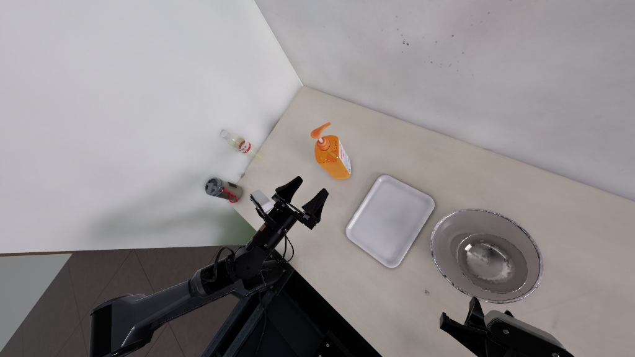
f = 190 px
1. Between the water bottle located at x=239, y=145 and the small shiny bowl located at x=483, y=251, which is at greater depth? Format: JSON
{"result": "water bottle"}
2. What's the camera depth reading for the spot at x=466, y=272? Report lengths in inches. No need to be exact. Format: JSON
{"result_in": 19}
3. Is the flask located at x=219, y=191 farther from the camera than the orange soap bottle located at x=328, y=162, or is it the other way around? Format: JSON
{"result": "flask"}
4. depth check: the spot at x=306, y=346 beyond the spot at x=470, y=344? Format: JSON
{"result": true}
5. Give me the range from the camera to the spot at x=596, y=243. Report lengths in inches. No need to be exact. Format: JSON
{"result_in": 18}
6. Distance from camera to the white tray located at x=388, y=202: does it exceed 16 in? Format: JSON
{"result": true}
